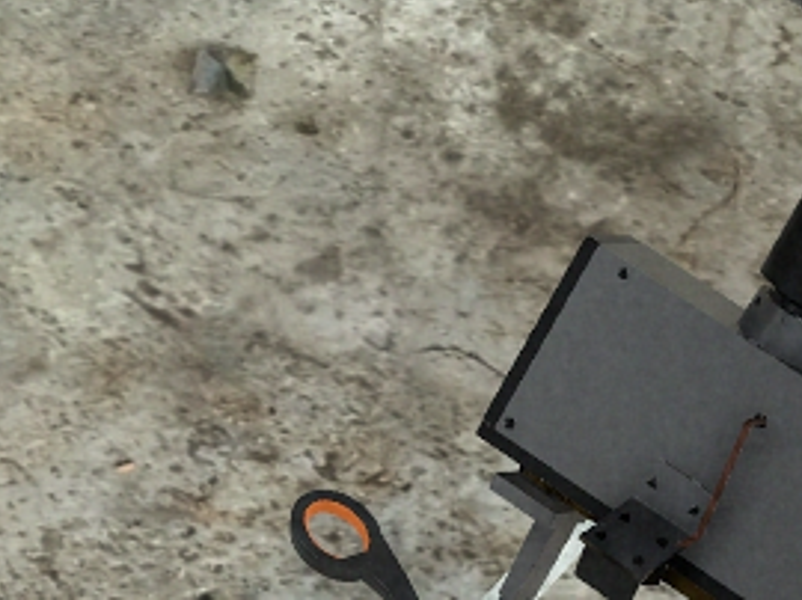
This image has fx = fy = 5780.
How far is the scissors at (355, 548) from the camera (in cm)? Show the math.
Actual size: about 3.1 cm
Endpoints: (314, 572), (382, 534)
Size in the image = sqrt((382 - 314)^2 + (572 - 534)^2) = 78 px
Depth = focal length * actual size / size in the image = 5780 * 3.1 / 78 = 229.7 cm
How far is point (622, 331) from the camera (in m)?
2.02
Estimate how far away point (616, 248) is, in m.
2.04
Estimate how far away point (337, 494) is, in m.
2.25
